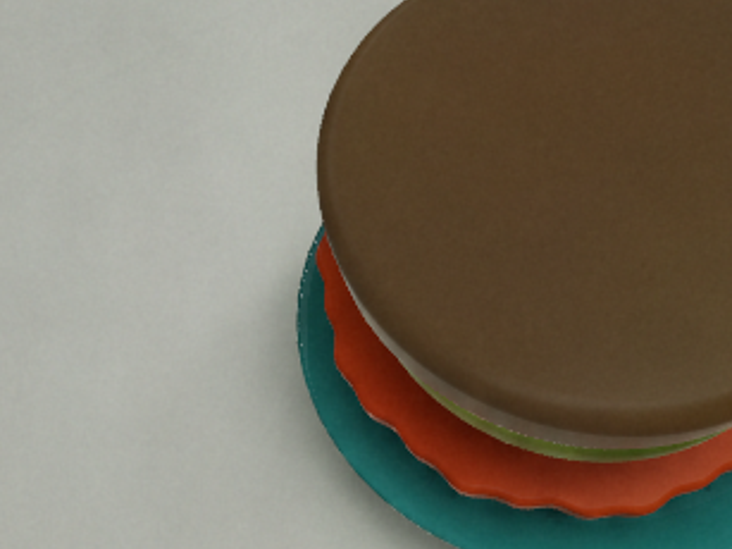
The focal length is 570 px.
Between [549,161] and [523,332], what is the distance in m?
0.021

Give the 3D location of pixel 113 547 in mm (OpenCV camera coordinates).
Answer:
(-38, 44, 96)

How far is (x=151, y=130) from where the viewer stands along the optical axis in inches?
6.19

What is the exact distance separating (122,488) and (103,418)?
0.56 inches

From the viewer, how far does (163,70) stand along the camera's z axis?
0.561 ft

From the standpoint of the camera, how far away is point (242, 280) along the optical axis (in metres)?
0.124

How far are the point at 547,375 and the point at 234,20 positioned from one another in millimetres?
157

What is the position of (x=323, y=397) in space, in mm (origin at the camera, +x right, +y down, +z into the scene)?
(-6, 20, 91)

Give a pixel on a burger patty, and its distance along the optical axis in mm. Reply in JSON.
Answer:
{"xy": [563, 130], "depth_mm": 65}

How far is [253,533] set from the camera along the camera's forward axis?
0.300 feet

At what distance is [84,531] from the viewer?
0.099 metres

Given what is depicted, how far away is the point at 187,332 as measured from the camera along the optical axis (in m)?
0.119

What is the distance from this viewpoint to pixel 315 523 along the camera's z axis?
0.295 ft

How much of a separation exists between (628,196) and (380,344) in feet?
0.131

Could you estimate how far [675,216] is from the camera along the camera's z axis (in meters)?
0.057
